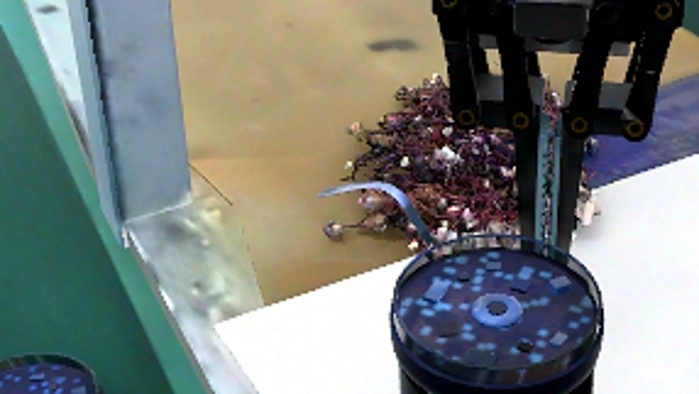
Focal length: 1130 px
Who's closer to the camera, the grey metal post seen at (152, 140) or the surface at (348, 55)? Reply in plain English.
Between the grey metal post seen at (152, 140) and the surface at (348, 55), the one more in the foreground is the grey metal post seen at (152, 140).

Who's closer to the camera, the surface at (309, 351) or the surface at (541, 47)? Reply in plain English.
Between the surface at (309, 351) and the surface at (541, 47), the one more in the foreground is the surface at (541, 47).

What depth would a depth sensor at the camera report for the surface at (262, 258), in cm? Reply in plain English.
From the lens, the surface at (262, 258) is about 57.0cm away.

Estimate how far the grey metal post seen at (152, 140) lies from the surface at (270, 206) in the physical scene. (Unit: cm) Reply in plain English.
The actual distance between the surface at (270, 206) and the grey metal post seen at (152, 140) is close to 7.0cm.

Say how far the surface at (541, 47) is from the surface at (309, 351). (Unit: cm) Reply in plain English.
Taking depth into account, the surface at (541, 47) and the surface at (309, 351) are 18.4cm apart.

depth from camera for the surface at (270, 206)
(Unit: cm) Reply in plain English.
From the lens, the surface at (270, 206) is about 60.6cm away.

Find out if the surface at (431, 197) is farther than 30cm from the camera
Return a boolean.
true

